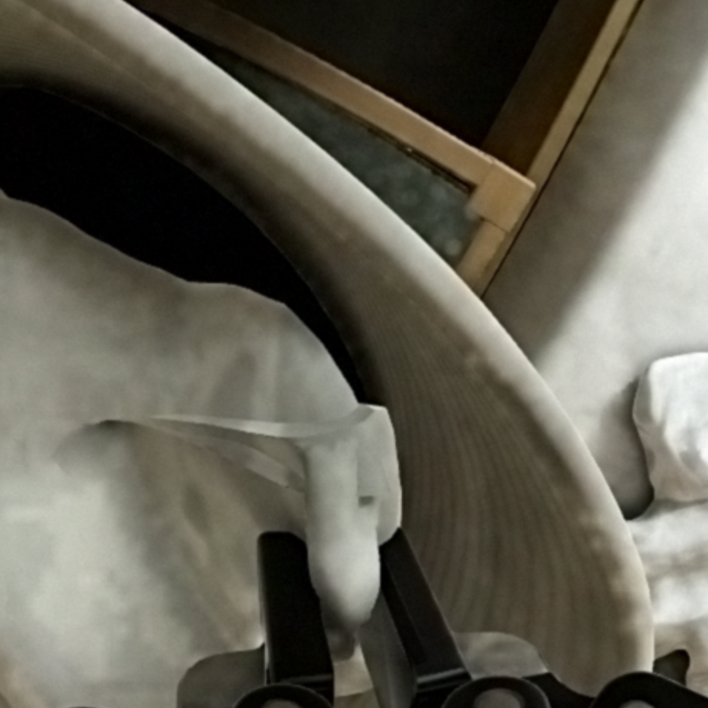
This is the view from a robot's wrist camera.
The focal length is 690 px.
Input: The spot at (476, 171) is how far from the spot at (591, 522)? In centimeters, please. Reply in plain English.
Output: Looks like 39.7 cm.
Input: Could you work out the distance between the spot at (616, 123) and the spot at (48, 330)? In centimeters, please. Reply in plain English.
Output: My estimate is 54.7 cm.
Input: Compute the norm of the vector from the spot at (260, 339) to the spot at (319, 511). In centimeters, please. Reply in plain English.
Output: That's roughly 3.5 cm.
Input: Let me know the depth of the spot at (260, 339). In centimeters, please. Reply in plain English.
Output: It's roughly 11.7 cm from the lens.
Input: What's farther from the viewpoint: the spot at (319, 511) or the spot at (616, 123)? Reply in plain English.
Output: The spot at (616, 123), it's more distant.
